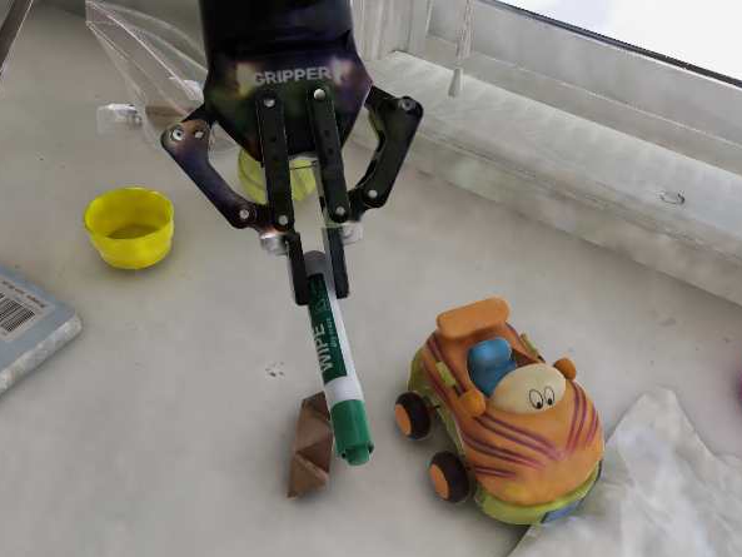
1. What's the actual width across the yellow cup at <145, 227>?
57 mm
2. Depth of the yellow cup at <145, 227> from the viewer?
476 mm
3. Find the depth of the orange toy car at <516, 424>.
323 mm
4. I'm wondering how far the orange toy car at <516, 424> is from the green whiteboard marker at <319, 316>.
113 mm
